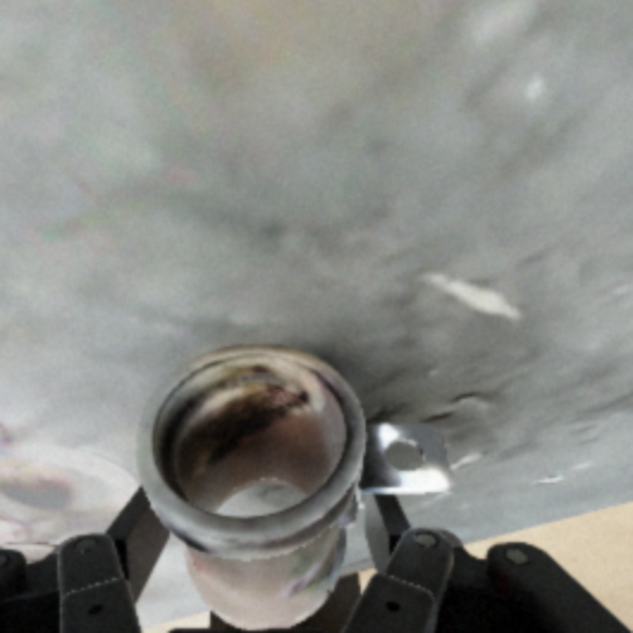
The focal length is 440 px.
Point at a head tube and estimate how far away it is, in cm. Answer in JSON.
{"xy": [278, 416], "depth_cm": 14.3}
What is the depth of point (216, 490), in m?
0.16
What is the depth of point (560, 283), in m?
0.11
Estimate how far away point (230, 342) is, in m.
0.13
